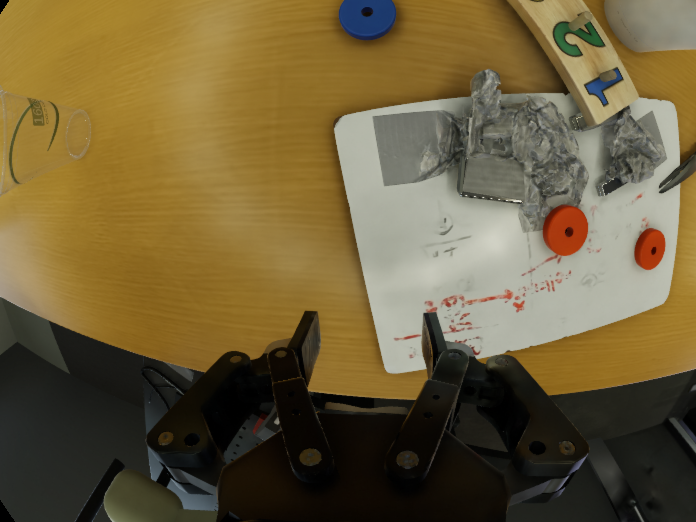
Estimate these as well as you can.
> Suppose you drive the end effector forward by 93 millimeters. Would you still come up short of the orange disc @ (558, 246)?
no
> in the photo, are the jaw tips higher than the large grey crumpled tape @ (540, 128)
no
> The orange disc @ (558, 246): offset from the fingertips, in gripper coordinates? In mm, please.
133 right / 33 up / 44 forward
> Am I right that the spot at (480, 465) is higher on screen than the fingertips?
no
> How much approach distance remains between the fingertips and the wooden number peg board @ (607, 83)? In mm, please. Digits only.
32
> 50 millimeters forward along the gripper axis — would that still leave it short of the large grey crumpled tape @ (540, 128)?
no
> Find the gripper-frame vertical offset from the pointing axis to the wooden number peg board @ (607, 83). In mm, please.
154 up
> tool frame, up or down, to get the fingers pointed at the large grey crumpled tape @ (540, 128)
up
